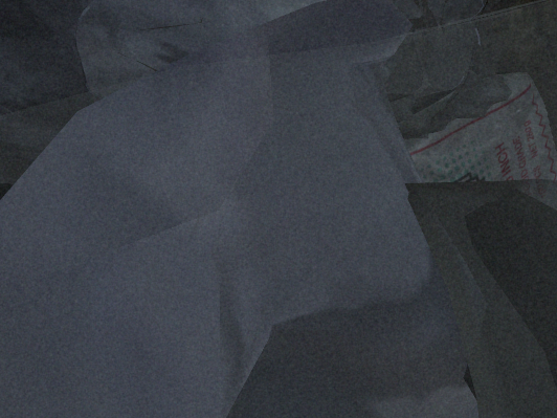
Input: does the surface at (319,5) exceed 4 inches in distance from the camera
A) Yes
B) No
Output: B) No
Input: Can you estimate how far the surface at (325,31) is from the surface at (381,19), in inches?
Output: 0.4 inches
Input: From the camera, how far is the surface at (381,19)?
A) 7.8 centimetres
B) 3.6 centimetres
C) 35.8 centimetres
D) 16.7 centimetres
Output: A) 7.8 centimetres
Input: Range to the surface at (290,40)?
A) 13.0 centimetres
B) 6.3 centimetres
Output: B) 6.3 centimetres
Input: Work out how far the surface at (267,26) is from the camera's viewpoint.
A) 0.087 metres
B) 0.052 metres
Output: B) 0.052 metres
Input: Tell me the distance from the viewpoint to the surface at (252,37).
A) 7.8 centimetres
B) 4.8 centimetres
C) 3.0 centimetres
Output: B) 4.8 centimetres
